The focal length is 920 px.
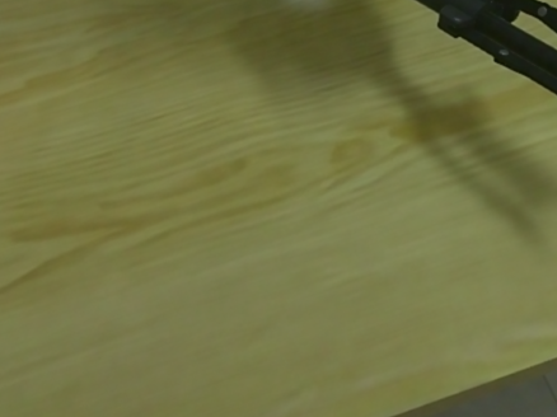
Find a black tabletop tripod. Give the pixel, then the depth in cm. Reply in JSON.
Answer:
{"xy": [496, 4], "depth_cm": 54.0}

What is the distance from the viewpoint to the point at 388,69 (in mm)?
649

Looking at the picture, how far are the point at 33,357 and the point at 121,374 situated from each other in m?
0.055

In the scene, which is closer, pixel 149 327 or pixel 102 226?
pixel 149 327

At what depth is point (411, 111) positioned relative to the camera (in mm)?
624

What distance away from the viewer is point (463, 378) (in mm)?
508

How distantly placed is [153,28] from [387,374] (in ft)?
1.095

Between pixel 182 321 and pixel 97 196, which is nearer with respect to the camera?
pixel 182 321

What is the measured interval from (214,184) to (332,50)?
0.464ft

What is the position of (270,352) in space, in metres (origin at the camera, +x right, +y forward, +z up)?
(-0.004, 0.533, -0.083)

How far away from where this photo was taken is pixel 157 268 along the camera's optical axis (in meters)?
0.576

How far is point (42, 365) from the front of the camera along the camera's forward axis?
548 mm

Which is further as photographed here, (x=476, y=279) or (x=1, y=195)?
(x=1, y=195)

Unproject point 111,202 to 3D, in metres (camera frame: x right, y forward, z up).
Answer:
(-0.109, 0.610, 0.004)

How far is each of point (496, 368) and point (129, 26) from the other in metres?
0.382

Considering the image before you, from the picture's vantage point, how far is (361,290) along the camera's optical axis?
0.549 m

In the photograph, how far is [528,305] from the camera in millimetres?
528

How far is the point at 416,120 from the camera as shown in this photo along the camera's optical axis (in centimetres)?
61.9
